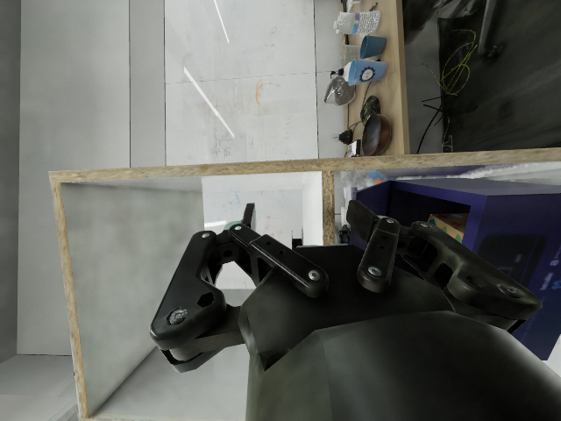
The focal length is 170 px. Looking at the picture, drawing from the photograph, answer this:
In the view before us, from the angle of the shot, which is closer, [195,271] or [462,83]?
[195,271]

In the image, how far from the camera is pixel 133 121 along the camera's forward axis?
135.5cm

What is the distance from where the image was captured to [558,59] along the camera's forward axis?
2.264 feet

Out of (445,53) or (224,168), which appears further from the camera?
(445,53)

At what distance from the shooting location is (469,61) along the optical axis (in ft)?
3.372

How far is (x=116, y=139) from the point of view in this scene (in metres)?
1.361

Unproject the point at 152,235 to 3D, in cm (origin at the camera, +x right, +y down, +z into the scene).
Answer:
(-23.3, 4.6, 30.4)

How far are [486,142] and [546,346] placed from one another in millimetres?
1309

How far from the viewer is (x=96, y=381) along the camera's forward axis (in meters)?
0.212

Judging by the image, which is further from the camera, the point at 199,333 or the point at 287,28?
the point at 287,28

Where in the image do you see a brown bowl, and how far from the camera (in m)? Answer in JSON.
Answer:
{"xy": [377, 139], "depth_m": 0.770}

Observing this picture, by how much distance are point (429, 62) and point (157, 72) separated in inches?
82.93

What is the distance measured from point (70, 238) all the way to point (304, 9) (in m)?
1.982

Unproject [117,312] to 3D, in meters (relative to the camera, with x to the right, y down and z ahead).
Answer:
(-0.234, 0.146, 0.239)

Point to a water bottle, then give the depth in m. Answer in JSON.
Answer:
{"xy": [350, 23], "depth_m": 0.739}

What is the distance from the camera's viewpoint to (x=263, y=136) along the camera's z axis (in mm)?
1289

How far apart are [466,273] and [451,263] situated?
1.3 cm

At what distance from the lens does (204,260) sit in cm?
8.1

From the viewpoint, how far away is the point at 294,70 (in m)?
1.285
